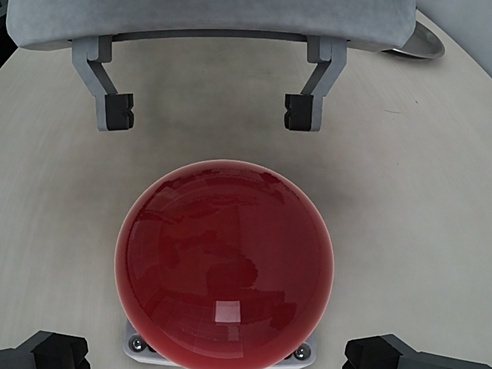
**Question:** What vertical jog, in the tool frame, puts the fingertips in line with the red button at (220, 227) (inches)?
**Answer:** 1.6 in up

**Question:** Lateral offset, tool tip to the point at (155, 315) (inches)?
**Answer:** 0.8 in to the left

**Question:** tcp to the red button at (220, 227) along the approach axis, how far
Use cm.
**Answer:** 1.2 cm

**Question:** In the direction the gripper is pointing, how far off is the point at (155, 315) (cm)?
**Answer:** 1.0 cm

